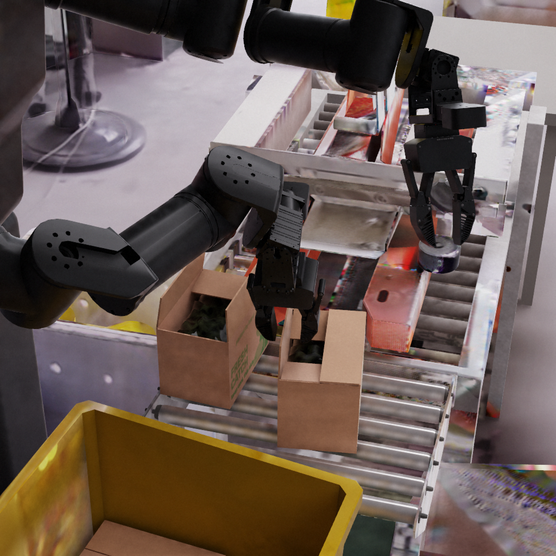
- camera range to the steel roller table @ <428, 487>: 1.5 meters.
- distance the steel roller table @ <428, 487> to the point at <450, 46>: 1.7 meters.
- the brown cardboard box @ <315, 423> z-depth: 1.5 meters.
